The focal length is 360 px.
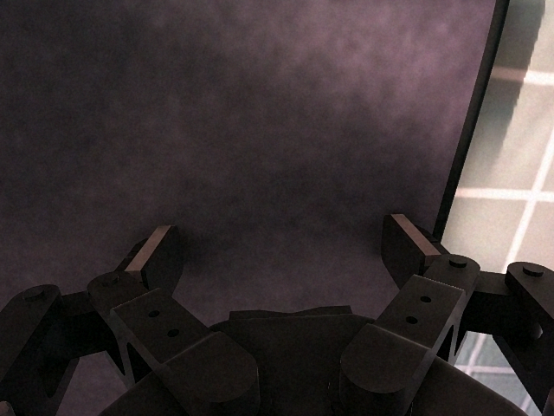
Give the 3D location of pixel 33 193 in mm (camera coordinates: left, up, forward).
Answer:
(95, 6, 140)

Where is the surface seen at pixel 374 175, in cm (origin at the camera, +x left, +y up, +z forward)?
(-3.9, 1.3, 14.3)

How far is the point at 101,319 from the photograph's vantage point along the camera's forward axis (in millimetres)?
101

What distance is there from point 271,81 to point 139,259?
0.076 meters

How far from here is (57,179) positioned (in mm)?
139

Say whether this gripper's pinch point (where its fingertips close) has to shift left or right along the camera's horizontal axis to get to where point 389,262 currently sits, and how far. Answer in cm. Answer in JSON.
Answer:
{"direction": "right", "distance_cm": 4.3}

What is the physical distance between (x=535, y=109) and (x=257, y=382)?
14.7 centimetres

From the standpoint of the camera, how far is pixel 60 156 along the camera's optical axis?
135 mm

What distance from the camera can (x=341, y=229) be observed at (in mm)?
151

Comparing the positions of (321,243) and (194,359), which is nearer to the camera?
(194,359)

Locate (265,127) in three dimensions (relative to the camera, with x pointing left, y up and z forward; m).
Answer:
(0.004, 0.030, 0.134)

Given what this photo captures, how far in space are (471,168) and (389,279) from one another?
0.191 ft

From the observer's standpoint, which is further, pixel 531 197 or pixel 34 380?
pixel 531 197

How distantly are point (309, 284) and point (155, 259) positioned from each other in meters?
0.071

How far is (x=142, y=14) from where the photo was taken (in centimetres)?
11.9

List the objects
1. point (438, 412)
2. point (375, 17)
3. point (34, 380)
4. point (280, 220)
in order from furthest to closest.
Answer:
point (280, 220) > point (375, 17) > point (34, 380) > point (438, 412)

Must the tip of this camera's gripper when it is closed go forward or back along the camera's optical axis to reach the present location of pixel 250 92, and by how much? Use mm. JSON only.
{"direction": "back", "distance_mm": 27}

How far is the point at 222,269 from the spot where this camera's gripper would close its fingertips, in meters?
0.029

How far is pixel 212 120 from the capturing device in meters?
0.132

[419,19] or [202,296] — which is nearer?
[419,19]

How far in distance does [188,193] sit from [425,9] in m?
0.107

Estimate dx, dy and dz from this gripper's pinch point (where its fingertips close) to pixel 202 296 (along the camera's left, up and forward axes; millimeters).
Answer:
(35, -28, 4)

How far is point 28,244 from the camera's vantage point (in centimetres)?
14.8

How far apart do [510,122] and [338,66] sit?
0.241ft

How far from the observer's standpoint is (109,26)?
4.73 inches

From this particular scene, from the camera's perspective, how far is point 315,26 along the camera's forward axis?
12.2 centimetres

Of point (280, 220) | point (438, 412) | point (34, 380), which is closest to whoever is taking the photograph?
point (438, 412)
